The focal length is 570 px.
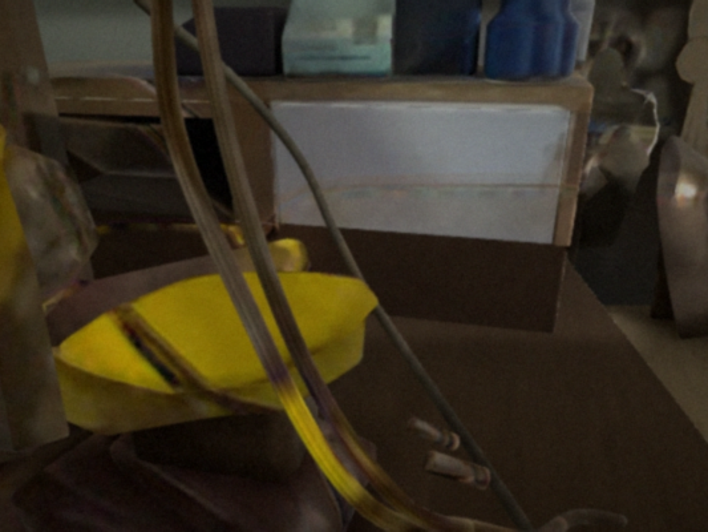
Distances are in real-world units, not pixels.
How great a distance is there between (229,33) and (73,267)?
0.555 feet

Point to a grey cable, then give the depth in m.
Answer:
(472, 447), 0.184 m

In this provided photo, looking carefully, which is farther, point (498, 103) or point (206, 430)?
point (498, 103)

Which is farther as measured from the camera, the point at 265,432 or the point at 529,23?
the point at 529,23

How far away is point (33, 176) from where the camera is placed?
0.745ft

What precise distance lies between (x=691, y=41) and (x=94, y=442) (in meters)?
0.436

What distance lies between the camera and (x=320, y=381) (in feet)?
0.306

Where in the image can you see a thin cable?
(409, 508)

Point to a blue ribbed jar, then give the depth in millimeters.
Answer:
(537, 56), 287 millimeters

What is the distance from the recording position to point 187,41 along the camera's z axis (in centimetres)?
21.3

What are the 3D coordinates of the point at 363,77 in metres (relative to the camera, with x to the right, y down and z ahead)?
(0.005, -0.106, 0.322)

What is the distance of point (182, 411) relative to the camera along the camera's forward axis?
0.193m

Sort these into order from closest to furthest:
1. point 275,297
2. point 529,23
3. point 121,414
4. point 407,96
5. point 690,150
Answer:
point 275,297 → point 121,414 → point 529,23 → point 407,96 → point 690,150

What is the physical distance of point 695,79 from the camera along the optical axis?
396 millimetres

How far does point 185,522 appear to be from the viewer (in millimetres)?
205

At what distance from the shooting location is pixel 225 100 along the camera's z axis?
8.6 centimetres

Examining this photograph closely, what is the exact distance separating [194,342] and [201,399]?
2.4 cm

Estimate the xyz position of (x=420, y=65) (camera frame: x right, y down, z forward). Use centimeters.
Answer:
(3.8, -11.5, 32.6)

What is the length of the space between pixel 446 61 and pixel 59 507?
0.933ft

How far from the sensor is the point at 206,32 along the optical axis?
8.5cm
